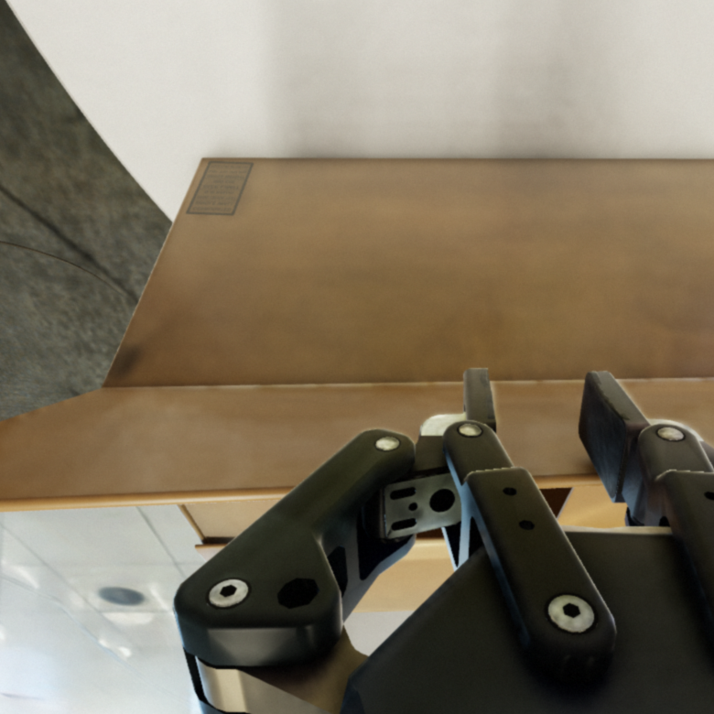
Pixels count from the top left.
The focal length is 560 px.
If the end effector travels 200 mm straight along where it's pointed, does it stop short of pixel 138,379? -> No
How far does pixel 238,434 sit from the gripper fingertips (mm)? Number only. -> 110
To aim at pixel 50,409, where should the TCP go, across and up or down (mm)? Number only. Use signs: + is right and up. -> (-207, -44)
With respect to the gripper, is pixel 138,379 located on the left or on the right? -> left
How far ahead of the fingertips is pixel 50,409, measured along the gripper's pointing direction (mm)? Number only. -> 79
